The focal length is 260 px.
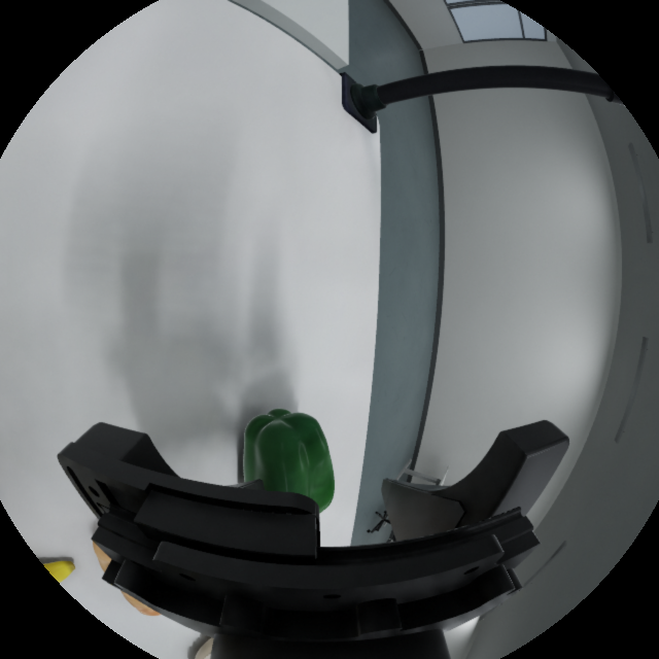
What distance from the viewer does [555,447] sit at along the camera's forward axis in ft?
0.127

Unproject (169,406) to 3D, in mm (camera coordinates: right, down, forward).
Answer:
(-97, 47, 130)

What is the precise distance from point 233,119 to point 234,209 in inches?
2.75

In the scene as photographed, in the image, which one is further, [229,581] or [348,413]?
[348,413]

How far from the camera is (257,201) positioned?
160 millimetres

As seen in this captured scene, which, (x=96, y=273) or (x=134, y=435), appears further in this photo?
(x=96, y=273)

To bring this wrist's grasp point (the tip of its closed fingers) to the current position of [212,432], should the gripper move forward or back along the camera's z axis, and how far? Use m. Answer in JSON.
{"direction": "forward", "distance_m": 0.020}

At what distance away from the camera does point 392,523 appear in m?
0.109

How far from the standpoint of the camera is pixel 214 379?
0.155 meters

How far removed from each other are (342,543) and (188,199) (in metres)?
0.563

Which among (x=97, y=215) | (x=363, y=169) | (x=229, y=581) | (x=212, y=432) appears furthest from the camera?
(x=363, y=169)

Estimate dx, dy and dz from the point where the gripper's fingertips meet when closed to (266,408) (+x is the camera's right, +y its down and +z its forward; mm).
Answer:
(-47, -33, 58)

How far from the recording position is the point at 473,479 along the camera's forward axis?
0.180 ft

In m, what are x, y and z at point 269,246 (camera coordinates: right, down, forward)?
(-0.044, -0.060, 0.176)

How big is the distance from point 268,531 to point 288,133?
23.7 cm

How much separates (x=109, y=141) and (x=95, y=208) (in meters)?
0.039

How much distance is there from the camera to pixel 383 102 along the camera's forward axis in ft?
0.694

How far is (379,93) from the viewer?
0.659 ft

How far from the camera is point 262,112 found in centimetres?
14.1

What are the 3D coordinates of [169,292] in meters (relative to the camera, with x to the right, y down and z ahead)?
(-0.090, -0.021, 0.124)

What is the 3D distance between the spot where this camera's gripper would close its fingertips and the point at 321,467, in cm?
3.2

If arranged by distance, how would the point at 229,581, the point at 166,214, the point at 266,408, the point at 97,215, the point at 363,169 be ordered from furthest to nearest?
the point at 363,169 → the point at 266,408 → the point at 166,214 → the point at 97,215 → the point at 229,581

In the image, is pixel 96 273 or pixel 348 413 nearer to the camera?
pixel 96 273

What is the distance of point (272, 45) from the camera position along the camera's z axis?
12.2cm

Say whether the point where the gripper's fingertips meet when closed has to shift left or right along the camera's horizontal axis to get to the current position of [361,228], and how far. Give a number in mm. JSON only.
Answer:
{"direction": "right", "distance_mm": 40}

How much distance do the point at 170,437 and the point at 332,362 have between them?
0.552 feet

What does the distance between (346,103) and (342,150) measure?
0.067 metres
